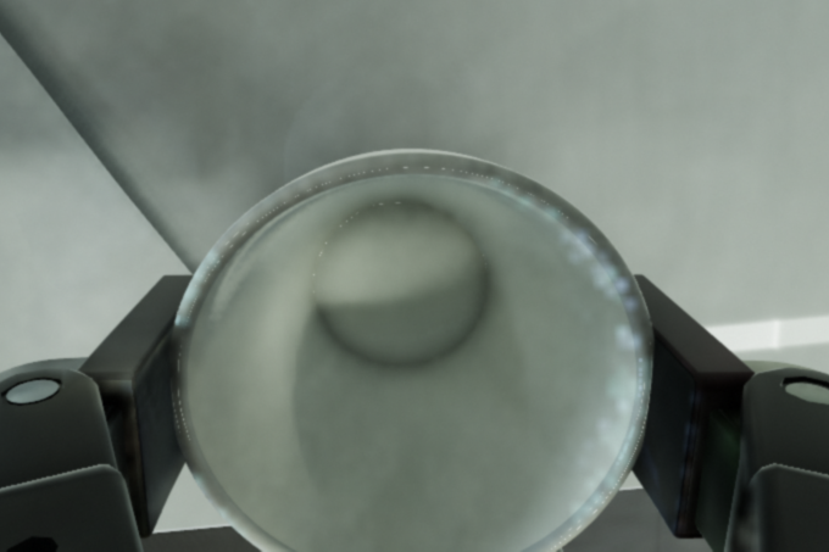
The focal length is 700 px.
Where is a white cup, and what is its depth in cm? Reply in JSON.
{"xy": [488, 406], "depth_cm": 12.3}
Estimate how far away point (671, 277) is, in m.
0.16
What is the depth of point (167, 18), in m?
0.14
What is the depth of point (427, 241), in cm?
12.9
